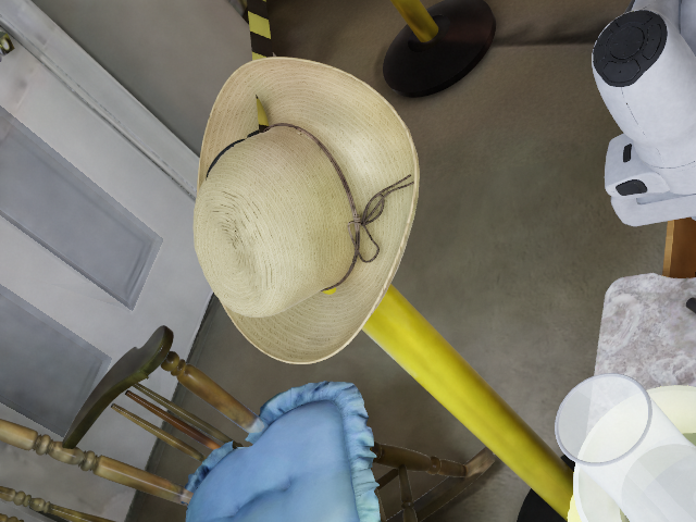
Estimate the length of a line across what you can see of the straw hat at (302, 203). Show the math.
True size ≈ 32.0 cm
Edge pixels: (272, 357), (330, 66)
Size in pixels = √((330 - 272)² + (357 - 66)²) = 297 px
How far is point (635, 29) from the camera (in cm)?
80.6
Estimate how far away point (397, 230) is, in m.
0.938
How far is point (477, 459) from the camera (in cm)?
167.0
